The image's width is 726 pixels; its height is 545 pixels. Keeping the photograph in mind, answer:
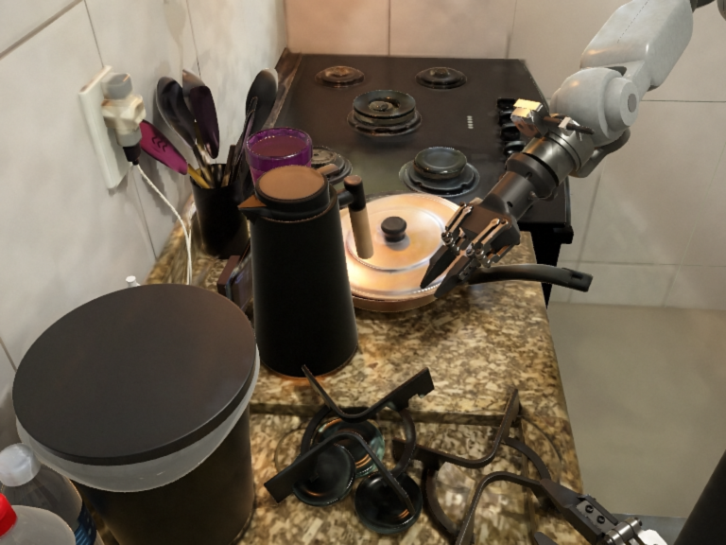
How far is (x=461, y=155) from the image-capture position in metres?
1.283

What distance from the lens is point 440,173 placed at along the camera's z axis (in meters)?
1.238

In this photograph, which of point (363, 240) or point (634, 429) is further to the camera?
point (634, 429)

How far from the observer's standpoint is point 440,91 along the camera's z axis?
5.288 ft

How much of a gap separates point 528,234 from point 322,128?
1.902 feet

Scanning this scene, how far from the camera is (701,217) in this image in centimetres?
205.0

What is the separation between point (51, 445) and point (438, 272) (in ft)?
1.529

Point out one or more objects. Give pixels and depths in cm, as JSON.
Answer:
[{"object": "black thermos jug", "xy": [285, 326], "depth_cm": 80.9}, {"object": "black ladle", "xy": [182, 123], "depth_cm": 98.8}, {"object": "wall plug adapter", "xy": [126, 109], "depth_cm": 75.9}, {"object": "black stove grate", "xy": [273, 486], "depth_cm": 72.2}, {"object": "frying pan", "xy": [491, 272], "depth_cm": 93.6}, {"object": "black bin", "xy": [170, 504], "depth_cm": 58.9}]

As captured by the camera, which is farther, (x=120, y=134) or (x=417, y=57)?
(x=417, y=57)

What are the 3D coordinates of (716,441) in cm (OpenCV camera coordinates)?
(100.2, 47.9, 185.0)

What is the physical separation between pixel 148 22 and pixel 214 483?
0.644 meters

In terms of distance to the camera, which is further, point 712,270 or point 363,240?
point 712,270

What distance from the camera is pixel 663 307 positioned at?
7.512 feet

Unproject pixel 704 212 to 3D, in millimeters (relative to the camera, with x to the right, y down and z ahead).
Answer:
(1069, -188, 2038)

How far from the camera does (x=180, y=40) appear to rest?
40.46 inches

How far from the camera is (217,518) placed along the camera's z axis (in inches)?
25.51

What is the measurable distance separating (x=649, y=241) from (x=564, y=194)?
1.047m

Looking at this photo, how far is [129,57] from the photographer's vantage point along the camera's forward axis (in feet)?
2.809
